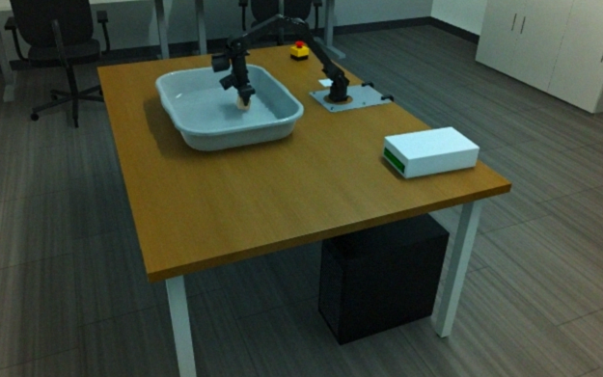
Pixel (374,192) and pixel (74,205): how much farther off is the second one?
1.17 m.
Does the camera see pixel (45,28) from a shorter distance than the control box near (431,144)?
No.
How far away does pixel (42,260) sit from the point where this was shot?
2.35 m.
Please tell me whether pixel (204,80) or pixel (16,230) is farther from the camera.
Pixel (16,230).
